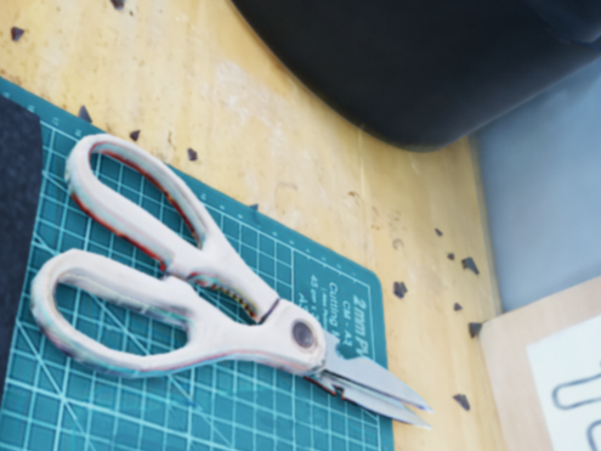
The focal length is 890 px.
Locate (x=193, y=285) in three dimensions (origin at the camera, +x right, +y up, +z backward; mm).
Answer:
(-42, -23, -348)

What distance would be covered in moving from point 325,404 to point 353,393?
0.045 feet

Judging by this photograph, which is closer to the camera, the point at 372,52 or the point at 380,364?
the point at 380,364

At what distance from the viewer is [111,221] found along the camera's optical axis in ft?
1.05

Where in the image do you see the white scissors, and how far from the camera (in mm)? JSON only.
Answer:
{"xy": [290, 340], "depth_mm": 354}

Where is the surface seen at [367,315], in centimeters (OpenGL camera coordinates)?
(3.1, -4.2, -42.0)

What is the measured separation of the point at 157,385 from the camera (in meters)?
0.31

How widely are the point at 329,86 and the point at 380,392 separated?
16.4 centimetres

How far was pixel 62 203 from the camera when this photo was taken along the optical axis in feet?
1.05

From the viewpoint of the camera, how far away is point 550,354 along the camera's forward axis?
447mm

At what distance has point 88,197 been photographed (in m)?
0.32

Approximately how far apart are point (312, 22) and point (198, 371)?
19.1 centimetres

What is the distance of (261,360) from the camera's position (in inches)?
13.62

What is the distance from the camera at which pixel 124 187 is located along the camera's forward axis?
1.128ft

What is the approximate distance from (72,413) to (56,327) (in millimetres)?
28

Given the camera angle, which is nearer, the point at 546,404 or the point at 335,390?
the point at 335,390

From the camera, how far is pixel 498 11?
42.2 centimetres

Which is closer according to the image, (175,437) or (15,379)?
(15,379)
